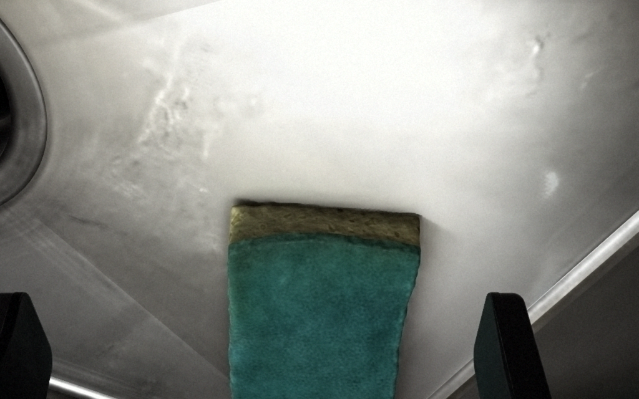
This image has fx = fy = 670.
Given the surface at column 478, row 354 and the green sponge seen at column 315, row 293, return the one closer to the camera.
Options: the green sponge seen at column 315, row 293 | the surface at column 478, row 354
the surface at column 478, row 354
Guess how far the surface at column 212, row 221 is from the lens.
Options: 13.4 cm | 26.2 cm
26.2 cm
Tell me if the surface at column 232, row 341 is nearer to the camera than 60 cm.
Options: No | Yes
Yes
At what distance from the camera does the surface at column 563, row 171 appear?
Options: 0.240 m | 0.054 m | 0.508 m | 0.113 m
0.240 m
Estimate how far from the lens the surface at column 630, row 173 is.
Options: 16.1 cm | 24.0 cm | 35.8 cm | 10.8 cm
24.0 cm
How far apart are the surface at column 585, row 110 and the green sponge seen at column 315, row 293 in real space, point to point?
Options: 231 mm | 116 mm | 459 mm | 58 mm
116 mm
